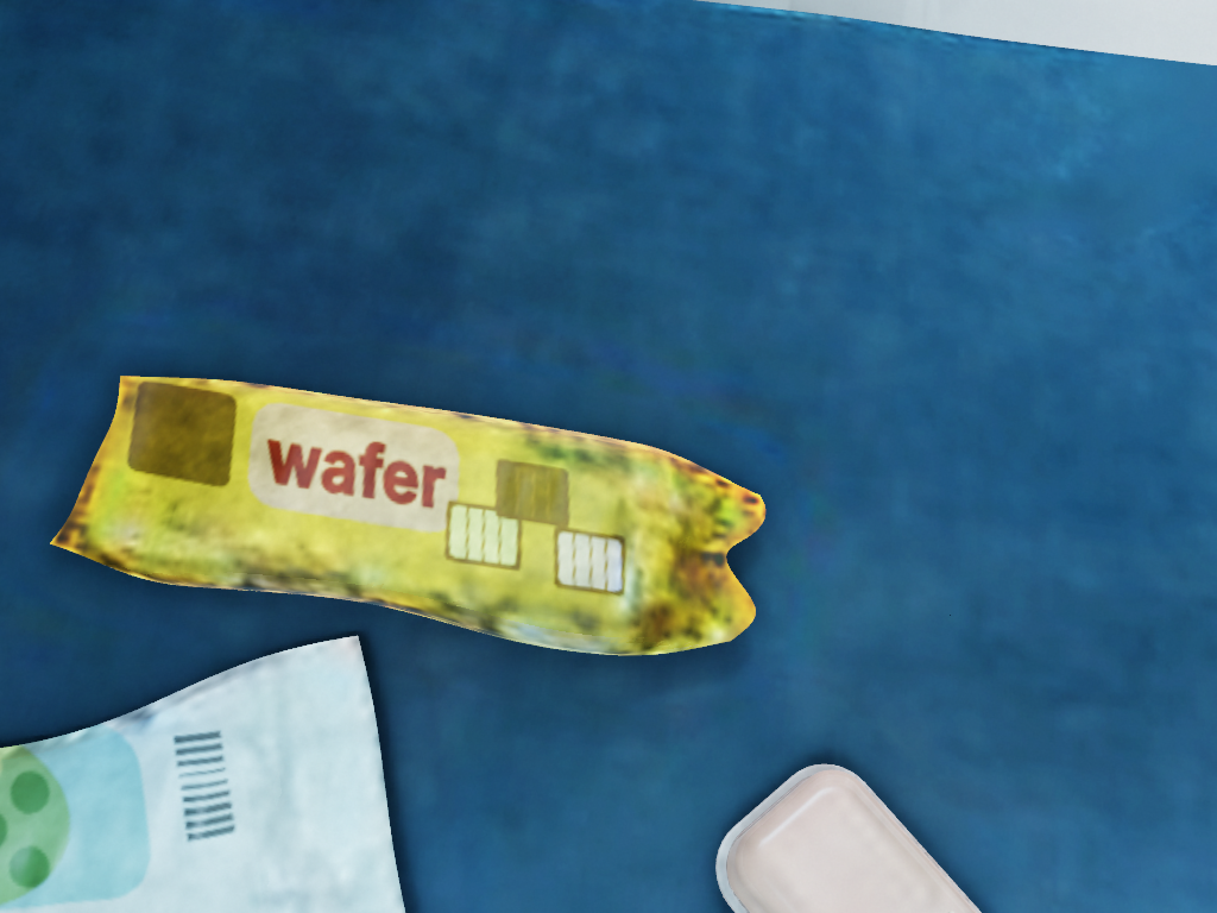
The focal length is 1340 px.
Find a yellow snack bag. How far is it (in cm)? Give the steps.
Pixel: (623, 559)
Edges: (93, 461), (729, 567)
Size in pixels = sqrt((729 - 93)^2 + (567 - 461)^2) = 645 px
Actual size: about 20.1 cm
Distance = focal length * actual size / size in pixels = 1340 * 20.1 / 645 = 41.8 cm
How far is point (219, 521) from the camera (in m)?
0.394
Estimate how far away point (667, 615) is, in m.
0.389
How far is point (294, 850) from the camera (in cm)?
36.1
